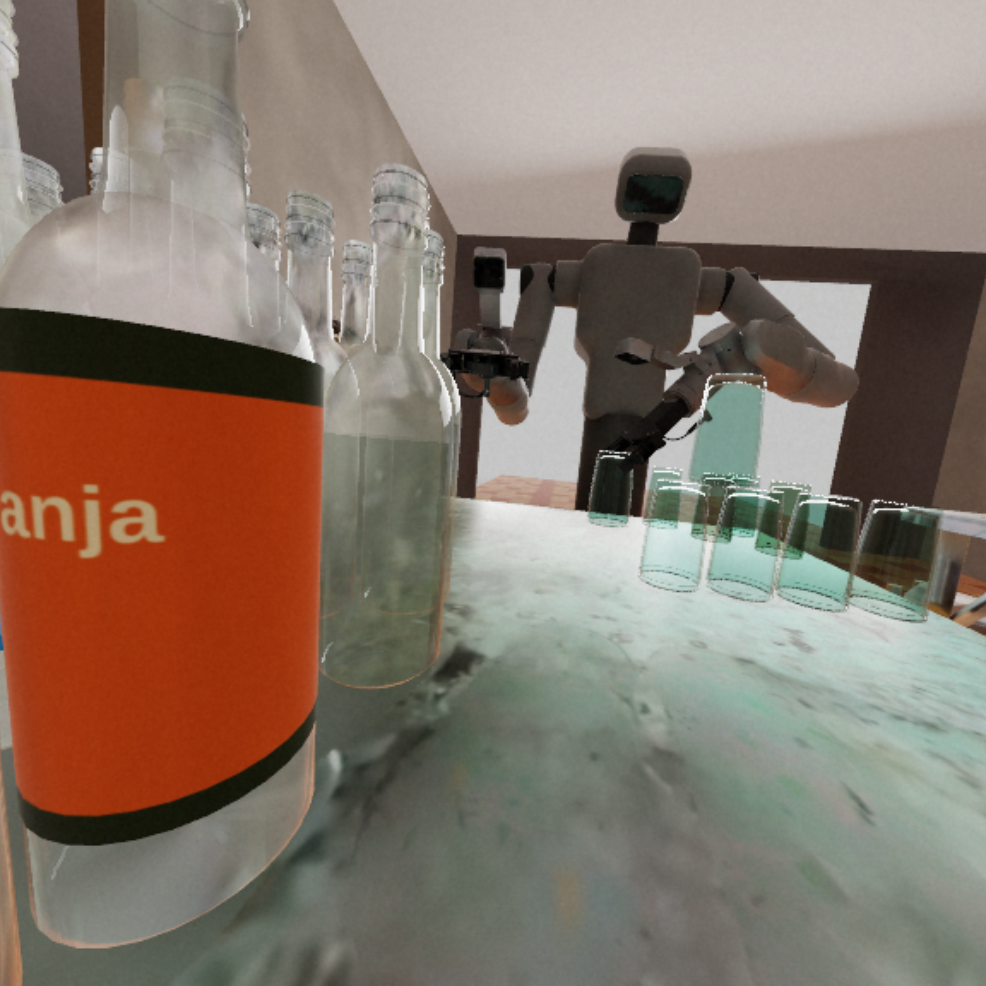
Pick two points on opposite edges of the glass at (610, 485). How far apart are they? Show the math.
Real span ≈ 11.2 cm
Edges: (607, 527), (613, 452)
Span in pixels = √((613 - 607)² + (527 - 452)²) = 75 px
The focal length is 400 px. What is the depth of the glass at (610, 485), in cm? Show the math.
Depth = focal length × real span / span in pixels = 400 × 11.2 / 75 = 59.7 cm
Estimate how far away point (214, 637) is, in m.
0.099
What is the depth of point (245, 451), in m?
0.098
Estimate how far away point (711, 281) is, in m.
0.883
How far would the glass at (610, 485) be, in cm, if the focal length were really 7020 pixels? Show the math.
Depth = focal length × real span / span in pixels = 7020 × 11.2 / 75 = 1048.3 cm
